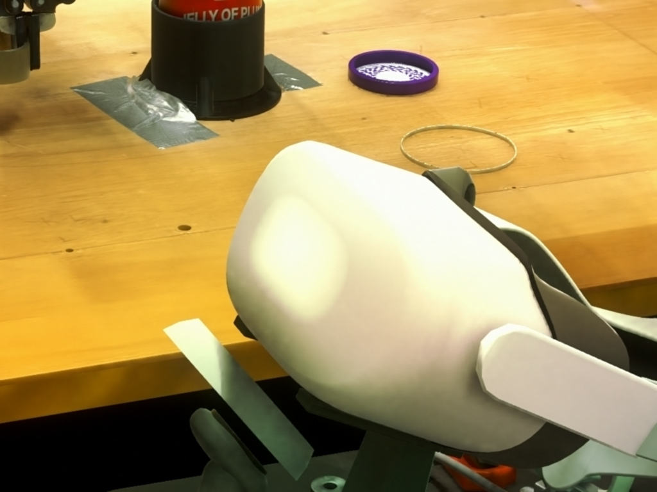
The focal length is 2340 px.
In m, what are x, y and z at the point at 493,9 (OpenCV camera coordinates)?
(0.131, -0.188, 1.850)

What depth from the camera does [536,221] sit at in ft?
4.882

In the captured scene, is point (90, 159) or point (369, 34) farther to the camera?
point (369, 34)

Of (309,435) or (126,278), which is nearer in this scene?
(126,278)

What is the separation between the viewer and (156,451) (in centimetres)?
240.1

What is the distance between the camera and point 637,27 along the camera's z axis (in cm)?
183.0

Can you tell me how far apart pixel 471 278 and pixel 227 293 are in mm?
430

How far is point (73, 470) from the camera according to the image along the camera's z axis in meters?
2.393

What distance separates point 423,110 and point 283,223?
25.44 inches

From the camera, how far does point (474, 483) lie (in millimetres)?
1190

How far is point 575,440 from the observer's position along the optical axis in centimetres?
100.3

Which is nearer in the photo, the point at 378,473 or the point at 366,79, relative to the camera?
the point at 378,473

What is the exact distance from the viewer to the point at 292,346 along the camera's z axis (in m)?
0.985

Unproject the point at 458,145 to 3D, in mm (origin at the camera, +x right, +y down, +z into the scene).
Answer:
(89, -69, 1596)

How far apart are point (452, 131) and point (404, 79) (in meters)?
0.095

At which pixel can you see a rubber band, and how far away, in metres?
[478, 129], 1.617 metres

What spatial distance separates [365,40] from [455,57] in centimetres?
7.2

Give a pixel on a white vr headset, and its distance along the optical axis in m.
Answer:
(468, 317), 0.952 m

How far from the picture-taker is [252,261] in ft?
3.366
